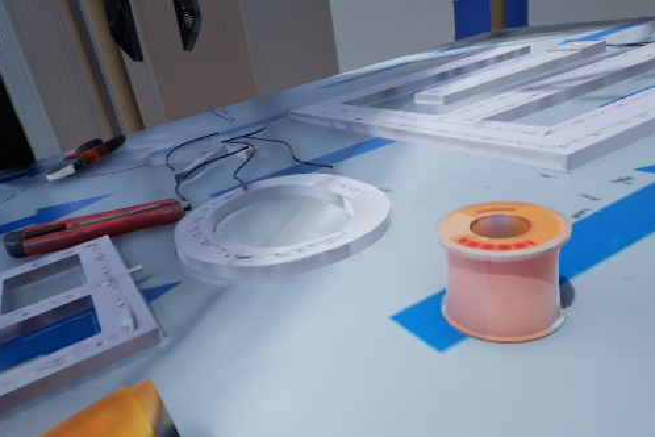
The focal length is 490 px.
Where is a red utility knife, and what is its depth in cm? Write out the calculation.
Pixel: (153, 211)
Opposite edges: (5, 247), (190, 206)
Apparent size = √((190 - 5)² + (247 - 206)²) = 189 px
Real size ≈ 13.9 cm
Depth = focal length × real size / apparent size = 490 × 13.9 / 189 = 36.0 cm
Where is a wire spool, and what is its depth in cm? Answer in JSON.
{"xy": [504, 269], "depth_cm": 17.4}
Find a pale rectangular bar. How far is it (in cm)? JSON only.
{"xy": [589, 46], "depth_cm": 61.1}
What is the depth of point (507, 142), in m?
0.353
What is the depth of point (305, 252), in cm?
26.6
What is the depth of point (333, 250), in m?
0.264
